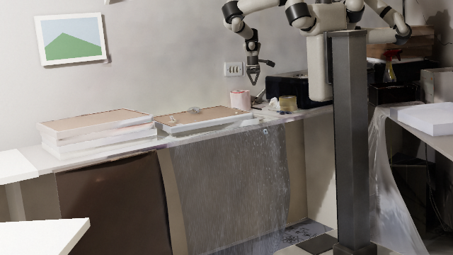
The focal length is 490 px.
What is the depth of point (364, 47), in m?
2.010
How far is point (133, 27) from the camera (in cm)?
245.5
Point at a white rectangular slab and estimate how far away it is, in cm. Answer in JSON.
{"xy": [442, 123], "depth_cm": 187.3}
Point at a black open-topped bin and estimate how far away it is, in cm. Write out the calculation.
Location: (377, 100)
Opposite edges: (368, 95), (416, 91)
Size in the image = √((416 - 368)² + (95 - 91)²) = 48 px
Actual size ≈ 25.8 cm
Distance from the camera = focal length × actual size / size in the image = 490 × 25.8 / 48 = 263.4 cm
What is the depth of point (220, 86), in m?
2.767
